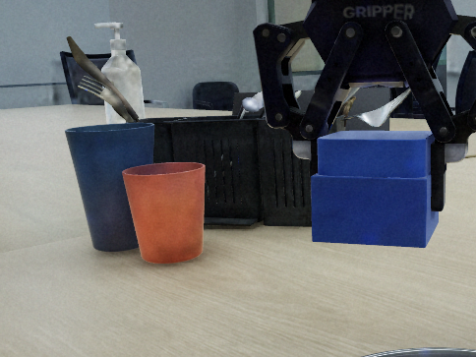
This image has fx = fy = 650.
Input: Can you estimate how far the orange cup at (167, 216) is from the blue block at (346, 202)? I need it in centimeters.
Output: 27.0
Input: Before the grasp: does the orange cup at (167, 216) fit within a 4 centimeters grip aperture?
Output: Nope
Input: How far back from the lens is the orange cup at (167, 216)? I need it in centimeters.
Output: 57.4
